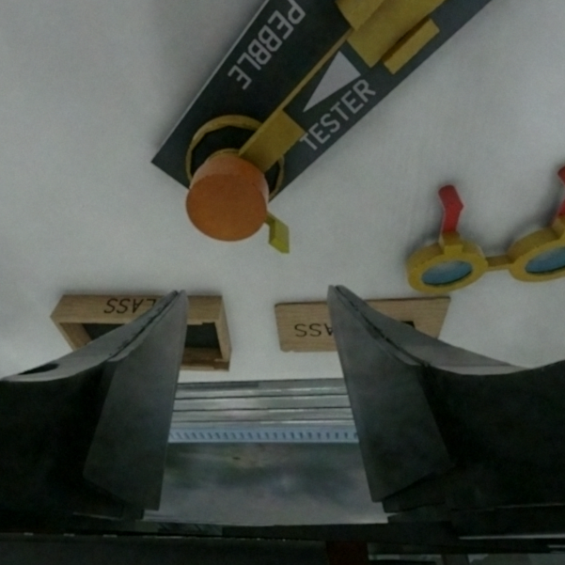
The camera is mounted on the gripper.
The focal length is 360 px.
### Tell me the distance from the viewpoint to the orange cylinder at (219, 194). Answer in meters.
0.149

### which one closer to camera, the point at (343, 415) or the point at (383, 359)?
point at (383, 359)

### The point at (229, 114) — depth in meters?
0.177

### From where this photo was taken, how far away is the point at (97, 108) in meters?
0.186

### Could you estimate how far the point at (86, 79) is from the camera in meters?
0.175

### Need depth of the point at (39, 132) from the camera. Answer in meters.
0.195

